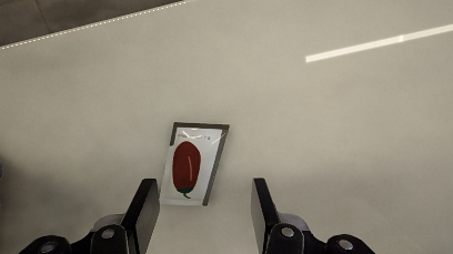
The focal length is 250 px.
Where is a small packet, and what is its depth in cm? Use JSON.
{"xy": [198, 156], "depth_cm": 16.6}
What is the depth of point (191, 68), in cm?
15.2
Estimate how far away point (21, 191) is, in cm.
18.3
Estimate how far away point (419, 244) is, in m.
0.21
